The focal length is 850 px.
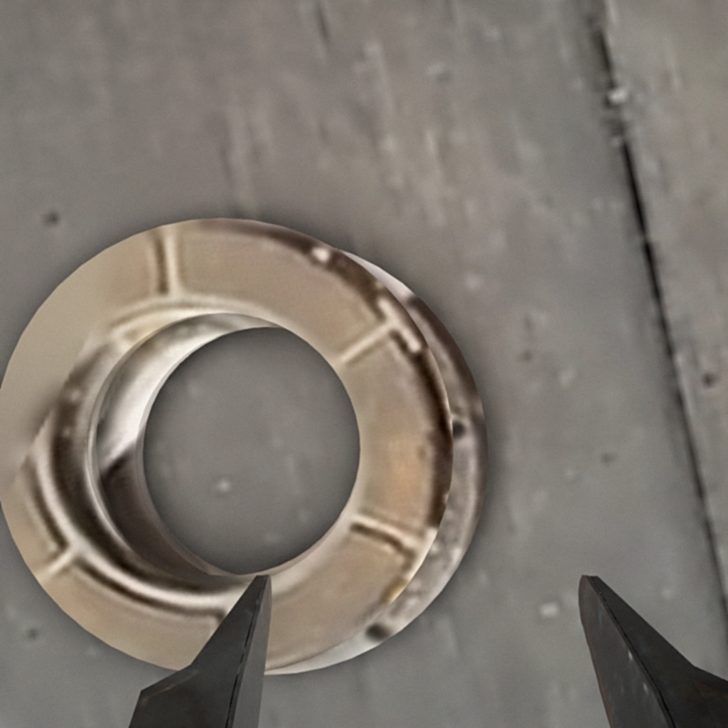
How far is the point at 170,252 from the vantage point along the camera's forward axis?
189mm

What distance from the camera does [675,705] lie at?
101 millimetres

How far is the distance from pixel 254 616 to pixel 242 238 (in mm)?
94

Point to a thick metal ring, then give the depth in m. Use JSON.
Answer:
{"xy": [75, 515], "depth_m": 0.191}

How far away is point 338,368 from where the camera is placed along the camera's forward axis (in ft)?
0.623

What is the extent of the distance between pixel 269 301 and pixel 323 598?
0.068 meters

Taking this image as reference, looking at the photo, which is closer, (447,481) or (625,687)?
(625,687)

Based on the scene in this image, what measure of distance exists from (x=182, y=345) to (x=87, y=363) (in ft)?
0.070

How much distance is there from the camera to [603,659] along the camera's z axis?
0.124 m

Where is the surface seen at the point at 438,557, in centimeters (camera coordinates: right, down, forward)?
(1.7, 4.6, 20.0)

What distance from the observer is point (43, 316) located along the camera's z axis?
0.621 ft

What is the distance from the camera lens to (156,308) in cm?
18.9

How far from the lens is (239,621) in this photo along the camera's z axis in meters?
0.119

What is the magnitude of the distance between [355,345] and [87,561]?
0.078m

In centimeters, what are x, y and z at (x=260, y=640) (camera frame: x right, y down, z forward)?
(-1.5, 4.0, 12.4)

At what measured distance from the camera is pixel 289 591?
7.57 inches

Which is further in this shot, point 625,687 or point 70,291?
point 70,291
